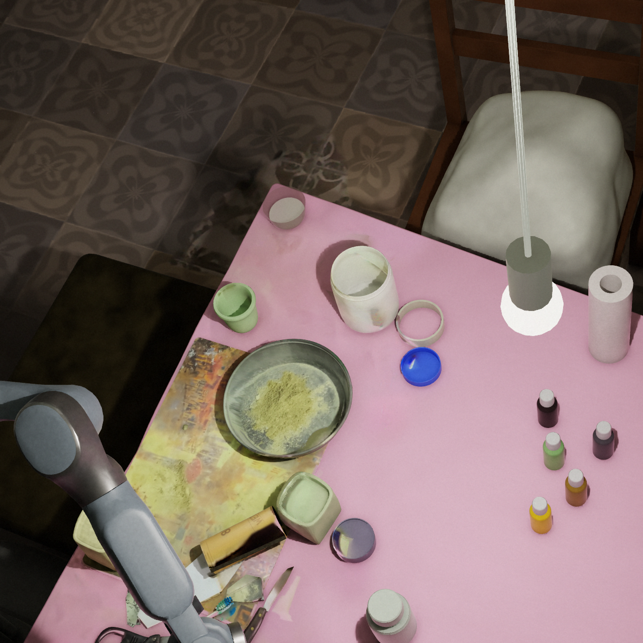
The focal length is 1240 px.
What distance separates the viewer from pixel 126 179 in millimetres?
3400

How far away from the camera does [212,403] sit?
219.4 cm

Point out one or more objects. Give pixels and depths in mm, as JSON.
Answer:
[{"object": "yellow sandpaper roll", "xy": [235, 548], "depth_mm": 1995}, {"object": "clear cup", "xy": [281, 199], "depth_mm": 2372}, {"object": "pale green container", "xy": [304, 494], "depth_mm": 1989}, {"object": "white cylindrical container", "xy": [367, 283], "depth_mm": 2253}, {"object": "grey metal bowl", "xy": [288, 421], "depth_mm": 2139}]

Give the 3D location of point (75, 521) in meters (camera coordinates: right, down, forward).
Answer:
(-0.485, 0.394, 2.442)

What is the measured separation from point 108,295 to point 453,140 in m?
0.83

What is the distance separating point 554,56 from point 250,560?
1156mm

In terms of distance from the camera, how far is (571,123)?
7.607 ft

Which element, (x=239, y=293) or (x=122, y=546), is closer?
(x=122, y=546)

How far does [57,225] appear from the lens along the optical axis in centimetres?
336.3

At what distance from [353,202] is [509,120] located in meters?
0.89

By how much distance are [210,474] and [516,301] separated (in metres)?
1.14

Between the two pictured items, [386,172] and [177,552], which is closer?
[177,552]

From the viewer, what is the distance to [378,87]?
3.40 m

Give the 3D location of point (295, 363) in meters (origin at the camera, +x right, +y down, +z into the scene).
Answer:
(-0.047, 0.075, 2.198)

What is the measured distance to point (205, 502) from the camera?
2.10 meters

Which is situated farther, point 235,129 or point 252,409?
point 235,129

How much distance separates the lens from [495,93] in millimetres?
3314

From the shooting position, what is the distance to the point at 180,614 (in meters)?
1.60
